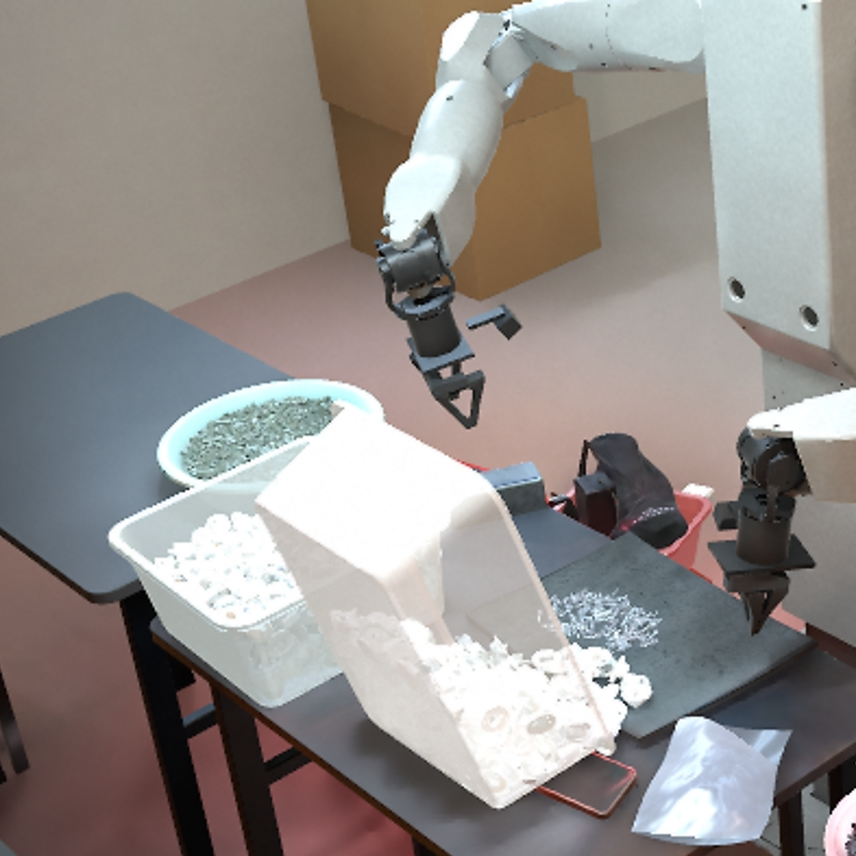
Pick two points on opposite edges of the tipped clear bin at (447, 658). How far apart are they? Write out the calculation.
Actual size ≈ 43.2 cm
Opposite edges: (333, 420), (533, 789)
Apparent size = √((533 − 333)² + (789 − 420)²) = 420 px
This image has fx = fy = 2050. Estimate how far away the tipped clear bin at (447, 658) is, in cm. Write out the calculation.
Depth = focal length × actual size / apparent size = 2050 × 43.2 / 420 = 210.9 cm
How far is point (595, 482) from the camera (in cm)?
301.9
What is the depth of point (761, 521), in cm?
218.0
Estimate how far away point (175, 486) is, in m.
2.78
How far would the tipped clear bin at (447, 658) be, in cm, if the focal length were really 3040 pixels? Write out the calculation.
Depth = focal length × actual size / apparent size = 3040 × 43.2 / 420 = 312.7 cm
